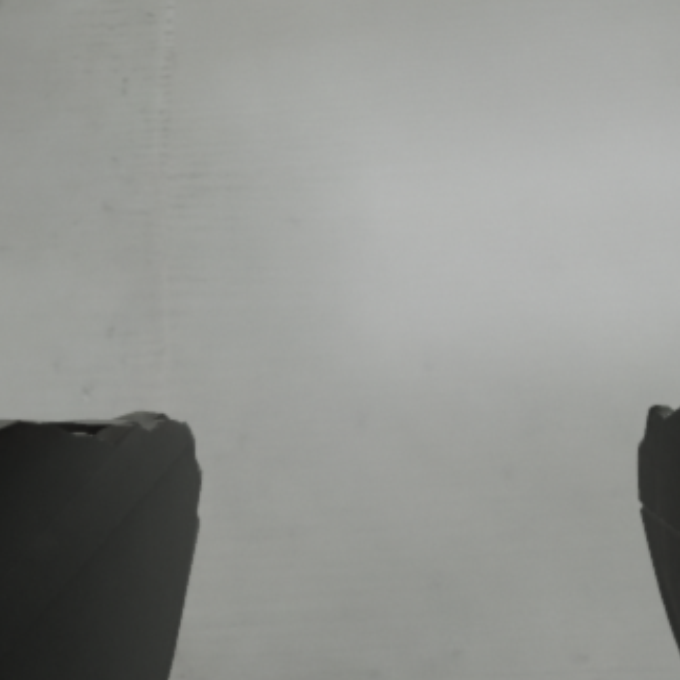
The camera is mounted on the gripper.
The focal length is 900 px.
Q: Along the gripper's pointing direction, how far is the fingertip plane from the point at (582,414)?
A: Approximately 14.1 centimeters
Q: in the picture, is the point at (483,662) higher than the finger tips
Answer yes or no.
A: No
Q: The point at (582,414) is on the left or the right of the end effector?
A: Right
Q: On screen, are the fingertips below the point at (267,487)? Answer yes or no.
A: No
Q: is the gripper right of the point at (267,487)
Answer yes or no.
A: Yes
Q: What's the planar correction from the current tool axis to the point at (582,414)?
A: Right by 5.4 centimeters / down by 12.6 centimeters
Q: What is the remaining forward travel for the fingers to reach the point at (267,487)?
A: Approximately 12.7 centimeters
